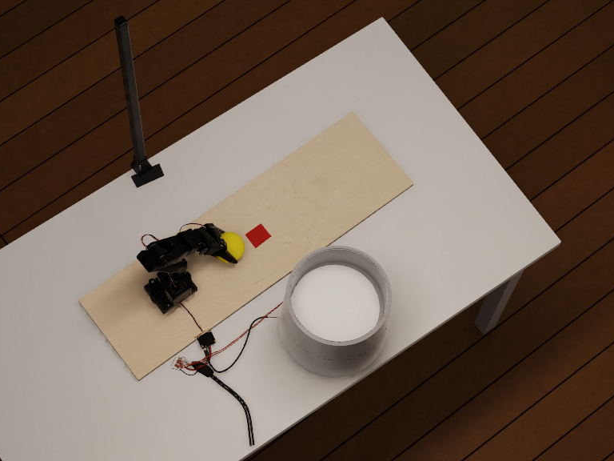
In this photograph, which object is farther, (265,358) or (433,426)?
(433,426)

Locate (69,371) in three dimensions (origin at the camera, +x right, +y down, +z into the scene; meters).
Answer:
(-0.553, 0.329, 3.665)

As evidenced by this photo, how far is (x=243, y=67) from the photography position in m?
4.769

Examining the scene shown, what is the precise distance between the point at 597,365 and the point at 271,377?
1.214 m

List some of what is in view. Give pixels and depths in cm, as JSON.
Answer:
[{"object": "large grey container", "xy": [343, 282], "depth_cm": 360.8}]

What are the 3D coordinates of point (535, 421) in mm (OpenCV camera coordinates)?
(644, 538, 4409)

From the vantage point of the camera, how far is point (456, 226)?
3836mm

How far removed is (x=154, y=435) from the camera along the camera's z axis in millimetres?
3618

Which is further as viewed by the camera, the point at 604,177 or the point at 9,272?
the point at 604,177

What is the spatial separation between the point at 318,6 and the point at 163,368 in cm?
160.0

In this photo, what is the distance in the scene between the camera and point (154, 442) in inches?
142.24

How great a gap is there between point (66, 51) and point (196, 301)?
4.396ft

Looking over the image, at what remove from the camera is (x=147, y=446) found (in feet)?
11.840

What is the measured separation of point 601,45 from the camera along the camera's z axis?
4.849 m

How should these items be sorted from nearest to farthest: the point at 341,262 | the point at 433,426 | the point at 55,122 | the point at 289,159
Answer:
the point at 341,262, the point at 289,159, the point at 433,426, the point at 55,122

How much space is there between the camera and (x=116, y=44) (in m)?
4.779

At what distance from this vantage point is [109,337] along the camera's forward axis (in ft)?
12.093

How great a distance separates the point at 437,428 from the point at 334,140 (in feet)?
3.186
